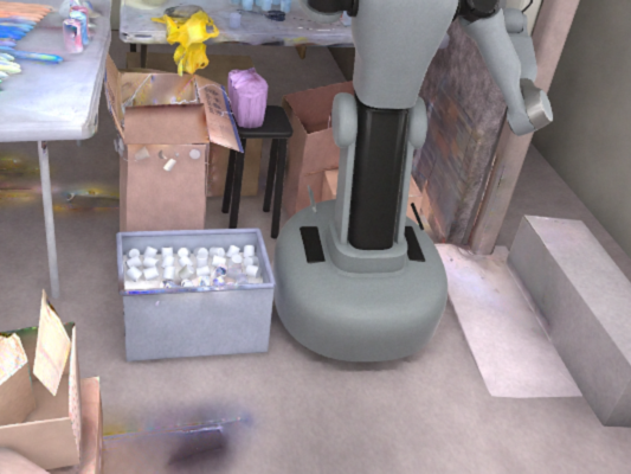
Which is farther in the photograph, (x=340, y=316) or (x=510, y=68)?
(x=340, y=316)

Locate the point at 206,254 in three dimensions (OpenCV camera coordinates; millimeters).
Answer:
(-347, 55, 2443)

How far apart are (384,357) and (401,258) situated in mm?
312

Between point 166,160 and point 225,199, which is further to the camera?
point 225,199

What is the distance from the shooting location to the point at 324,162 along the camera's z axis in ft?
9.47

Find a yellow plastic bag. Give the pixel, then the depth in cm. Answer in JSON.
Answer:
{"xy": [195, 56], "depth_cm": 256.7}

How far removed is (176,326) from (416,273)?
2.506 feet

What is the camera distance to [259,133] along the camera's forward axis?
8.596 ft

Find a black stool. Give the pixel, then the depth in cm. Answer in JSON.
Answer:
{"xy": [279, 132], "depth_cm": 264.0}

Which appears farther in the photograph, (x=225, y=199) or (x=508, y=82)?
(x=225, y=199)

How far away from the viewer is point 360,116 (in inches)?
88.40

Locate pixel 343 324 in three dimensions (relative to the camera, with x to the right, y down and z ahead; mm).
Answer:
(85, 260, 2288)

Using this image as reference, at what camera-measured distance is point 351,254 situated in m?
2.35

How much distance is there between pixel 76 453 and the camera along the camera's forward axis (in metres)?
1.76

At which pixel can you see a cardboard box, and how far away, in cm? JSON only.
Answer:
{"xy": [148, 132], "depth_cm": 225.3}

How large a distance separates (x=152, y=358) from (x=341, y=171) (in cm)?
81.4

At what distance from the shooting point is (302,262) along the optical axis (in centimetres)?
241.4

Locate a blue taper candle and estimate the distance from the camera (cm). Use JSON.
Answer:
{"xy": [23, 55], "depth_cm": 222.7}

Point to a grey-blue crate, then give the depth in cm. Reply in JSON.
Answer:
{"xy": [182, 319], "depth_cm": 228.2}

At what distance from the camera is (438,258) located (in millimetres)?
2534

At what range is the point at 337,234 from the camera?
2.40 m

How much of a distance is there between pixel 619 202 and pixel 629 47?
0.63m
